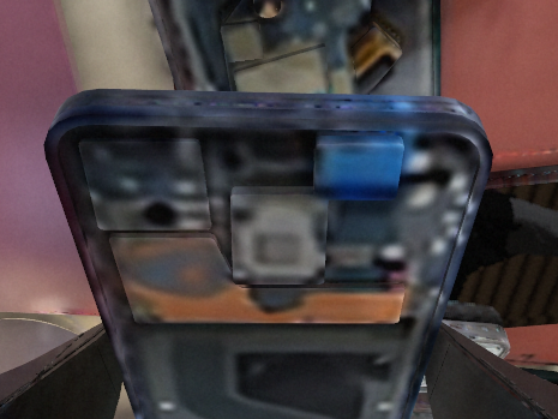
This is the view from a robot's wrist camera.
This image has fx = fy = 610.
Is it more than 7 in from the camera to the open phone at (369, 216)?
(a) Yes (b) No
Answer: (b)
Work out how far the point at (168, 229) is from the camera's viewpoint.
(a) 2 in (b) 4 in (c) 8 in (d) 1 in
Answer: (b)
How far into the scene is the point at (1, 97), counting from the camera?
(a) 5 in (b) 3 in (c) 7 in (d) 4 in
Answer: (c)
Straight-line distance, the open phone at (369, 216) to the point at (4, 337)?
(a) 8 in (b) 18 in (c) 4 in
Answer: (a)
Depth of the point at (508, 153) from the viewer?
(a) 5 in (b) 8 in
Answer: (b)
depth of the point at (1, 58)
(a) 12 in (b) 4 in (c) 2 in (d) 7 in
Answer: (d)
